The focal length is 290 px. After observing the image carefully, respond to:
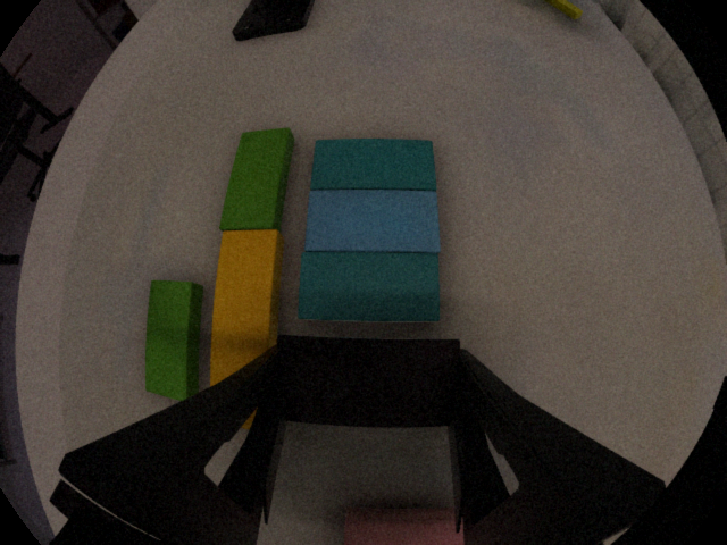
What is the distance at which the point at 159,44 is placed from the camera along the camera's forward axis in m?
0.207

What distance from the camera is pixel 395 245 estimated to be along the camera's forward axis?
0.130 m

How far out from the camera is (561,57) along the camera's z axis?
17.6 cm

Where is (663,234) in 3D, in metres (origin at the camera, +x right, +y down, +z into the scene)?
(0.233, -0.030, 0.138)

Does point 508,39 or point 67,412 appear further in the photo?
point 508,39

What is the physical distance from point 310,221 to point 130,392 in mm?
157

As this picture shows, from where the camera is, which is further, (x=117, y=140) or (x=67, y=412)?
(x=117, y=140)

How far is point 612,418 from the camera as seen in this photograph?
0.116m

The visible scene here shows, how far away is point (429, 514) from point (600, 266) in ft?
0.554

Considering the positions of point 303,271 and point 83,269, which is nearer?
point 303,271

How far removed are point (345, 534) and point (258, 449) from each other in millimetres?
79

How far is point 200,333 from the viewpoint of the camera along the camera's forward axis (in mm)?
137

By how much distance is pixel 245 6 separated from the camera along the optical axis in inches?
8.23

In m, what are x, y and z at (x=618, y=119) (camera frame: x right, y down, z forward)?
(0.224, -0.134, 0.160)

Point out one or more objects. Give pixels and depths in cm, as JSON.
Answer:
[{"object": "teal block", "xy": [387, 159], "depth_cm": 13.9}, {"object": "light blue block", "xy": [329, 227], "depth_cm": 13.3}, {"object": "green block", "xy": [175, 341], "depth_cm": 12.4}]

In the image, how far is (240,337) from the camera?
0.124m

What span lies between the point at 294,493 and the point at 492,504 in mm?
103

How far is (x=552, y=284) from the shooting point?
0.444 feet
